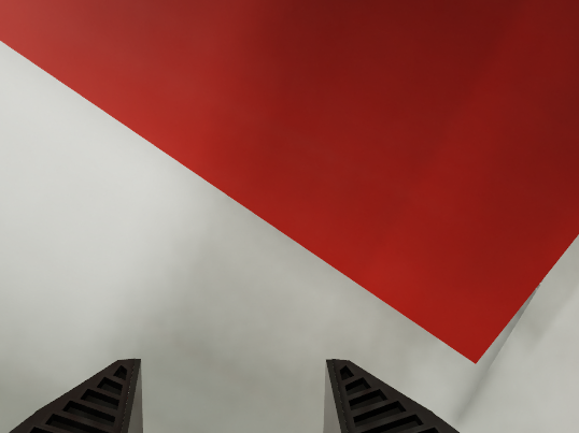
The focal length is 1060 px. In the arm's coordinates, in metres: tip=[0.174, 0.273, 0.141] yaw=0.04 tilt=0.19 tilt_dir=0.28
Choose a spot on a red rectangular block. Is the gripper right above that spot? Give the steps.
Red rectangular block: at (432, 91)
Spot straight below the gripper: (129, 154)
Error right in the image ~ 0.102 m
Error up in the image ~ 0.027 m
Image right, in the arm's axes = (cos(yaw), sin(yaw)) = (cos(0.04), sin(0.04)) = (0.999, 0.040)
Image up, in the arm's axes = (-sin(yaw), cos(yaw)) = (-0.040, 0.999)
Move = error right * image right + error up * image up = 0.102 * (0.999, 0.040) + 0.027 * (-0.040, 0.999) = (0.101, 0.031) m
Target = tip + move = (0.174, 0.273) + (0.101, 0.031) = (0.275, 0.304) m
Length of the move = sqrt(0.101**2 + 0.031**2) = 0.106 m
Lined up (within 0.02 m)? 0.106 >= 0.02, so no
